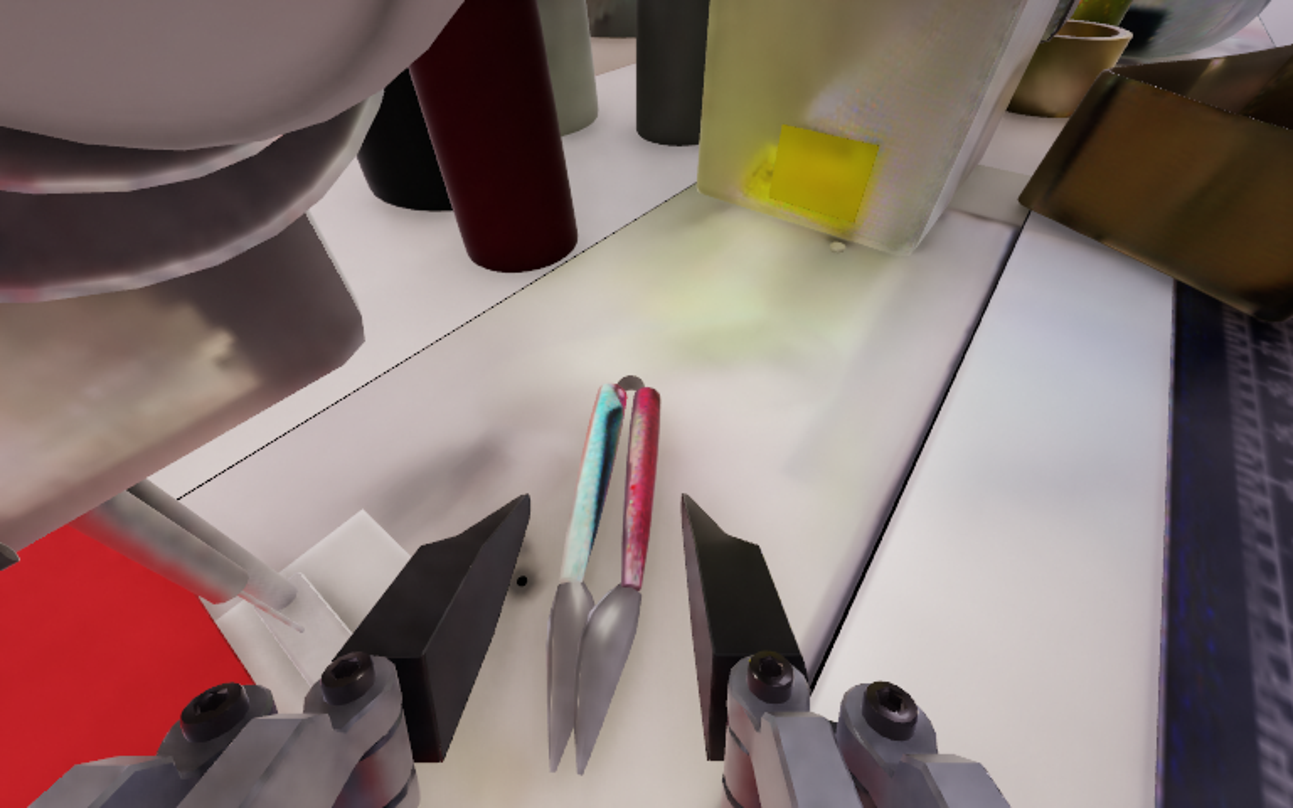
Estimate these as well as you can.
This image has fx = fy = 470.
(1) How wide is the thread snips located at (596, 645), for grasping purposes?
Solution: 2.0 cm
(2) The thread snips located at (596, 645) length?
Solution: 9.4 cm
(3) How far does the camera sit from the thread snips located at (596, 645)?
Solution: 10.3 cm
